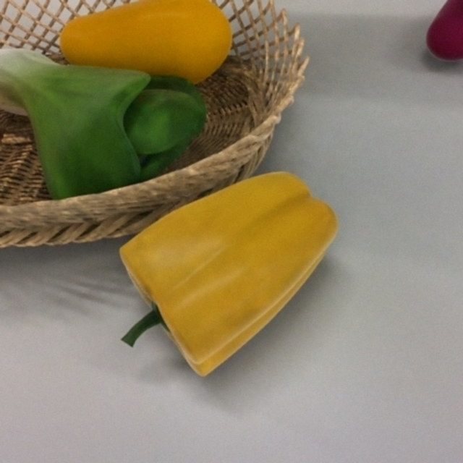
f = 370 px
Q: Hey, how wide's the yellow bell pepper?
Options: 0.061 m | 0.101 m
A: 0.061 m
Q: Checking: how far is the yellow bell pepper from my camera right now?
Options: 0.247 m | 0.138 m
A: 0.138 m
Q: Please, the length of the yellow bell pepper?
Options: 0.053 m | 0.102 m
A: 0.102 m
